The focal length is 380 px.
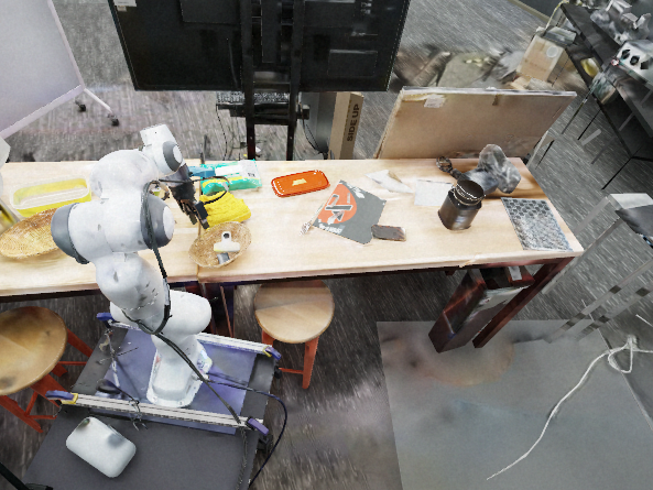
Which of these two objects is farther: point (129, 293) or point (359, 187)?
point (359, 187)

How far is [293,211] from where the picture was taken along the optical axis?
5.027ft

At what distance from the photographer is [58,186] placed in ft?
4.71

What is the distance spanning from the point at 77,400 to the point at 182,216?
26.56 inches

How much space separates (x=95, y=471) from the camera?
1.10 meters

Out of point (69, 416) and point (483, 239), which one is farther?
point (483, 239)

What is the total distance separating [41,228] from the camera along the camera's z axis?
4.331ft

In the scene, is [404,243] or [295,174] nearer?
[404,243]

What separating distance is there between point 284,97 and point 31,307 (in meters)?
1.69

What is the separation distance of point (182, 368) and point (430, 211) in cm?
110.5

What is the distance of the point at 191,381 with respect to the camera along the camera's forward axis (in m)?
1.21

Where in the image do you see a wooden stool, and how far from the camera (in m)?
(292, 323), 1.564 m

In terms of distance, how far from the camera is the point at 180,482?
3.606ft

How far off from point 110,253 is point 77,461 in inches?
29.52

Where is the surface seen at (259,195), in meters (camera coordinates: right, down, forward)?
(-0.271, -0.203, 1.569)

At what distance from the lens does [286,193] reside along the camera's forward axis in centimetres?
157.5

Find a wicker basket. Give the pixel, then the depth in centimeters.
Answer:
(247, 239), 137.8 centimeters

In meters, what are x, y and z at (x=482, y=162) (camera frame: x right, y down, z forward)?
(0.721, -0.381, 1.751)

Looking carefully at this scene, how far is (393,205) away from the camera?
5.298ft
